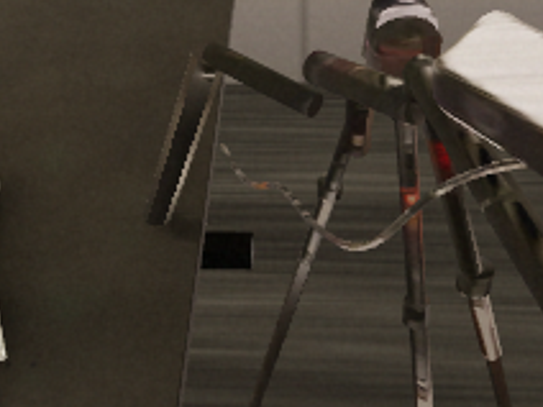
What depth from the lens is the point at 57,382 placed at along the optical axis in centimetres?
70.5

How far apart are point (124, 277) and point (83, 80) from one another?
0.41 meters

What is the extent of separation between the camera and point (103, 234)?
852mm

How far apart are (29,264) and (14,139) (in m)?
0.24

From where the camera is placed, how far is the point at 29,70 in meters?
1.12

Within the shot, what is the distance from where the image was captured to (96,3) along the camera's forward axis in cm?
127.9

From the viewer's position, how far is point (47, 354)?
0.73 meters

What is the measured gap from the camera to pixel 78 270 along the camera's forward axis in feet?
2.66

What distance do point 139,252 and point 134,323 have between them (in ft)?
0.33

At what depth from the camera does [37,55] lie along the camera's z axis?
115.5 cm

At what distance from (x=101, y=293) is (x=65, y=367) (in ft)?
0.31

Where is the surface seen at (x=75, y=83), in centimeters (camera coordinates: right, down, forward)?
(-28.6, -17.5, 109.1)

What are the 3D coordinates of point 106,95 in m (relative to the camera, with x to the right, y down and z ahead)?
(-0.235, -0.152, 1.063)

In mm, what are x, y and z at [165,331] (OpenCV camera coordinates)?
(-105, 123, 746)

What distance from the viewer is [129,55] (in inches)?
45.13

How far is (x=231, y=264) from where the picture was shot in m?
1.85
